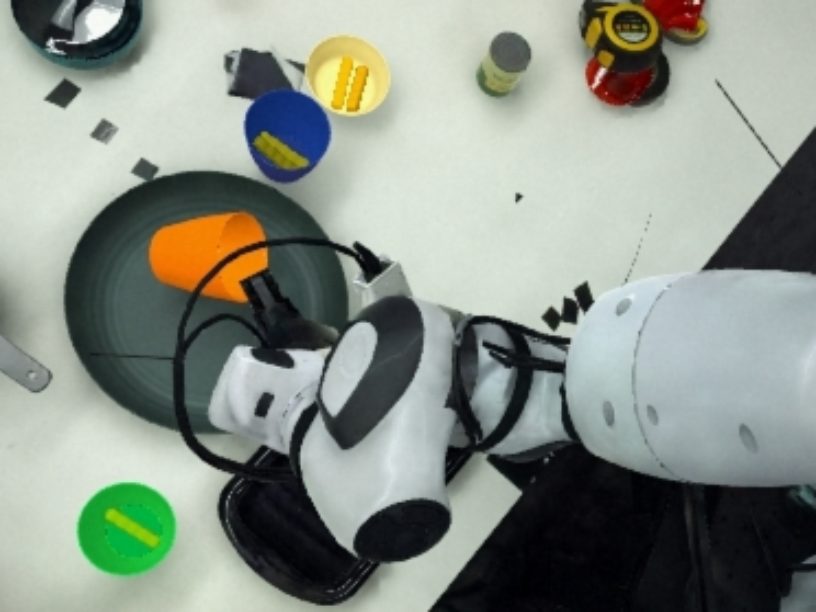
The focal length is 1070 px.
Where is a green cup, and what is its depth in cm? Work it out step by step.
Position in the image: (119, 551)
Edge pixels: (76, 529), (175, 529)
Size in the image = 175 - 76 = 99 px
True size ≈ 8.1 cm
Depth = focal length × true size / size in the image = 1070 × 8.1 / 99 = 87.5 cm
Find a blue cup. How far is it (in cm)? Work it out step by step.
Position in the image: (284, 123)
Edge pixels: (254, 103), (315, 164)
Size in the image = √((315 - 254)² + (164 - 103)²) = 86 px
True size ≈ 8.5 cm
Depth = focal length × true size / size in the image = 1070 × 8.5 / 86 = 105.8 cm
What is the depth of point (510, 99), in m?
1.13
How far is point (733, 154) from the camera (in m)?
1.20
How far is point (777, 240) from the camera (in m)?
2.08
